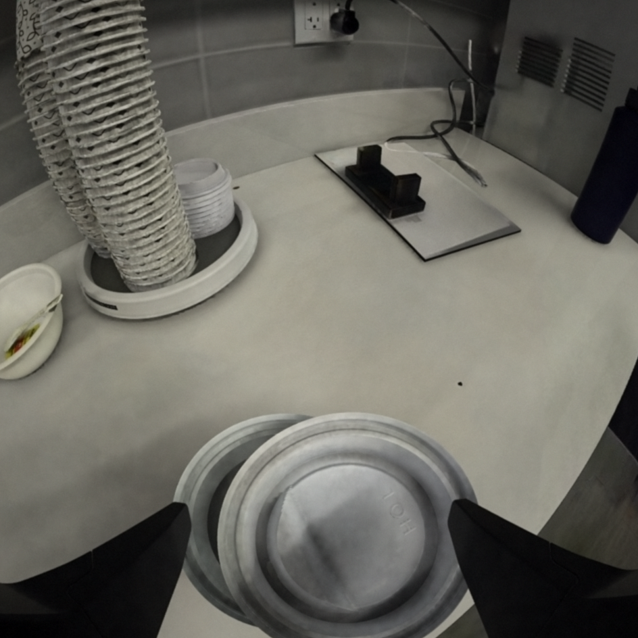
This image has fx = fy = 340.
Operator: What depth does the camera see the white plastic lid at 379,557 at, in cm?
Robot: 10.6 cm from the camera.
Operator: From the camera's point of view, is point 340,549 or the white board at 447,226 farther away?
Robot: the white board at 447,226
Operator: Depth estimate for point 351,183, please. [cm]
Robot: That's 49.1 cm.
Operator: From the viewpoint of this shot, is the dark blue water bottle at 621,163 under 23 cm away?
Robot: Nope
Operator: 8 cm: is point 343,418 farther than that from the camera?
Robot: Yep
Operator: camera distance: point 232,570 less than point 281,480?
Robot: Yep
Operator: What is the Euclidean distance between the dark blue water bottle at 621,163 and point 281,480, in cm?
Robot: My estimate is 60.4 cm.
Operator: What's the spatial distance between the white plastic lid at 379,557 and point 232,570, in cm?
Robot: approx 5.3 cm
